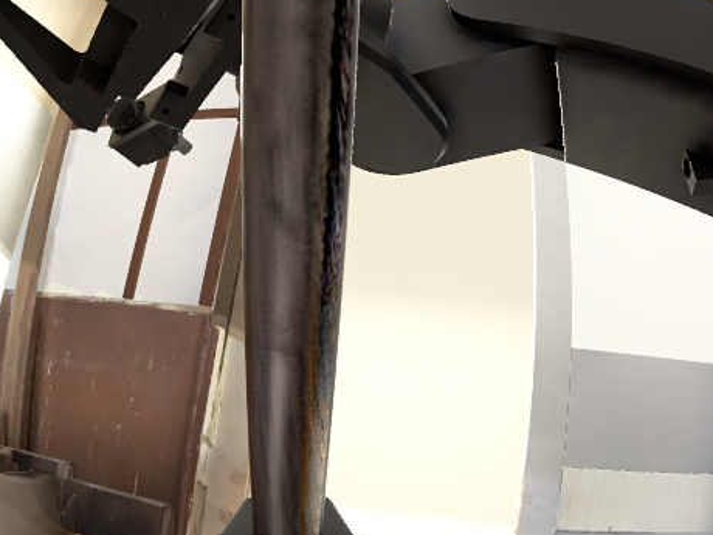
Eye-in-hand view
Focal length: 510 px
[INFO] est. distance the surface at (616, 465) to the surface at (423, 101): 940 mm
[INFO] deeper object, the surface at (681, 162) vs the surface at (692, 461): the surface at (692, 461)
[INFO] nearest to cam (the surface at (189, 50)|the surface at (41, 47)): the surface at (41, 47)
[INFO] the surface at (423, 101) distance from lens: 184 mm
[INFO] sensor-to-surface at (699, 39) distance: 133 mm
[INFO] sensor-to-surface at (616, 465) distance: 857 mm
